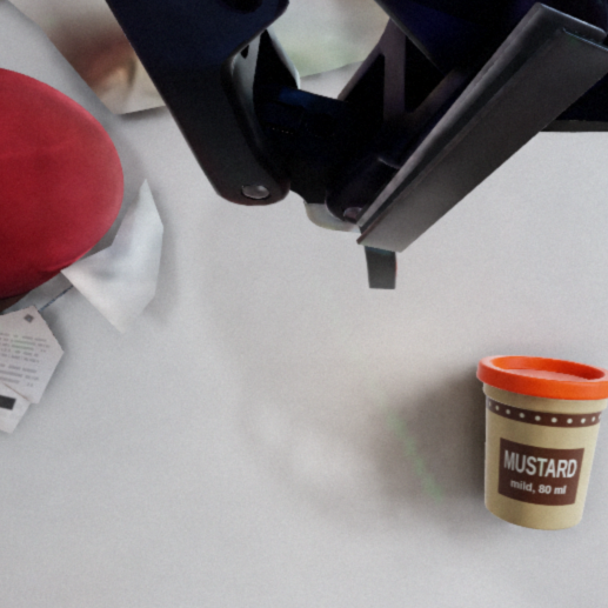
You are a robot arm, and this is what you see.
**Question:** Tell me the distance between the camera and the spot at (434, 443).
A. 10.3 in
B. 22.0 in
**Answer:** A

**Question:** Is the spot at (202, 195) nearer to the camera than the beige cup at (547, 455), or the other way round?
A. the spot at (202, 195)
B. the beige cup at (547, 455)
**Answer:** B

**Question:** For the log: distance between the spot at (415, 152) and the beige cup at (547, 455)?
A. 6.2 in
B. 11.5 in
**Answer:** A

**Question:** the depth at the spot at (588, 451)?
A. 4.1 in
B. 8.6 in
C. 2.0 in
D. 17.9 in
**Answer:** B

